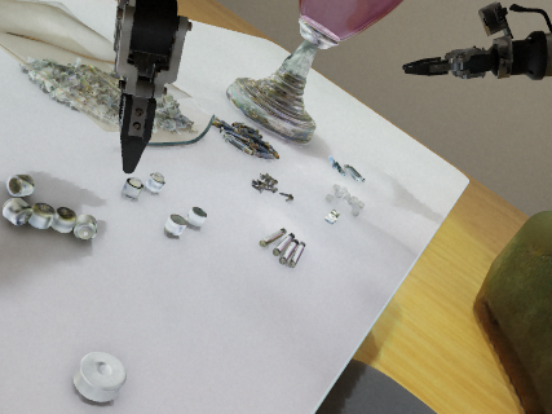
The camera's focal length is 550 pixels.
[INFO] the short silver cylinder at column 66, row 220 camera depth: 35.7 centimetres
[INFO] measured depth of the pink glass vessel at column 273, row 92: 83.7 centimetres
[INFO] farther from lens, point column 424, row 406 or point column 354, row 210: point column 424, row 406
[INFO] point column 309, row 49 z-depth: 83.1 centimetres
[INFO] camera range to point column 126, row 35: 31.5 centimetres
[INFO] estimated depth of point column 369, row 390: 78.4 centimetres
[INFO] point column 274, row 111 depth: 81.4 centimetres
